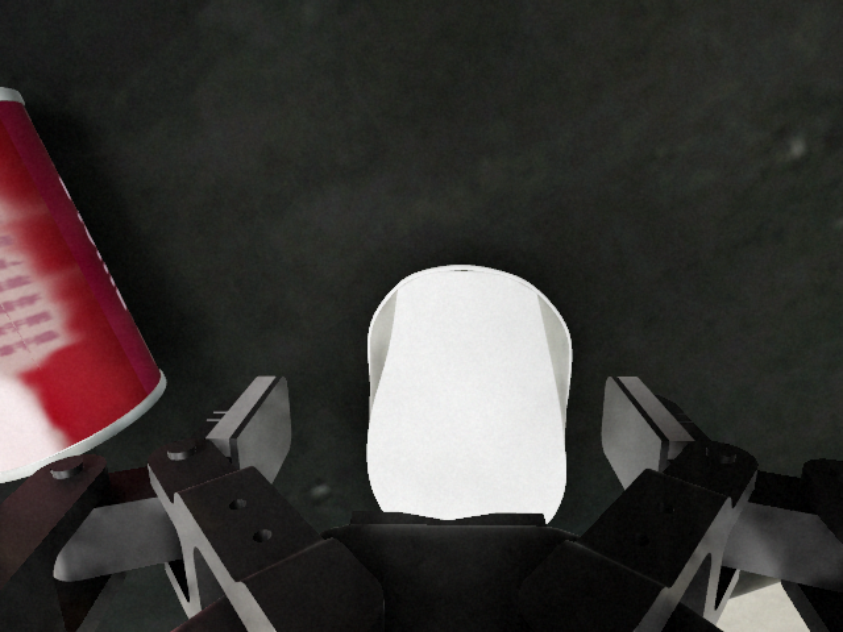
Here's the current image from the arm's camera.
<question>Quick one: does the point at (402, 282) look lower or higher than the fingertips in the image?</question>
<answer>The point at (402, 282) is higher in the image.</answer>
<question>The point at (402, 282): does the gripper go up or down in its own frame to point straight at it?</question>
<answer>You'd move up.</answer>
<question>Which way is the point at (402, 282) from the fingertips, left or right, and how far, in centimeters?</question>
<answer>Best guess: 1.2cm left.</answer>
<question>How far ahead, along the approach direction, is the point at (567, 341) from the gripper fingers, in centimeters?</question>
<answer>Roughly 1.0cm.</answer>
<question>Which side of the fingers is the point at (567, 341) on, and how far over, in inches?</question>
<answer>Looks like 1.4in right.</answer>
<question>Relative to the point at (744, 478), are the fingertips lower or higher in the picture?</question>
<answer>In the picture, the fingertips appear higher than the point at (744, 478).</answer>
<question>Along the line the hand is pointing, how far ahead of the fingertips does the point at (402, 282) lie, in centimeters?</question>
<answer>1.0cm more.</answer>
